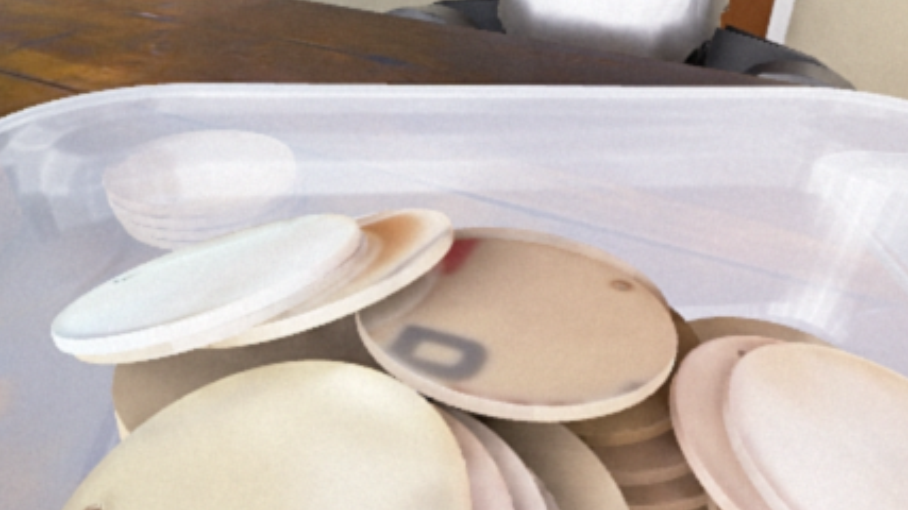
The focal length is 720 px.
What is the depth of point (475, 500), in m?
0.08
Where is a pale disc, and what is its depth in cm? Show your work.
Pixel: (203, 285)
Opposite edges: (53, 335), (359, 233)
Apparent size = √((359 − 53)² + (335 − 233)²) = 323 px
Real size ≈ 4.5 cm
Depth = focal length × real size / apparent size = 720 × 4.5 / 323 = 10.0 cm
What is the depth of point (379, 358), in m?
0.10
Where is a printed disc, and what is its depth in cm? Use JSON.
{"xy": [568, 324], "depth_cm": 10.8}
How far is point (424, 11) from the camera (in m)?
0.47
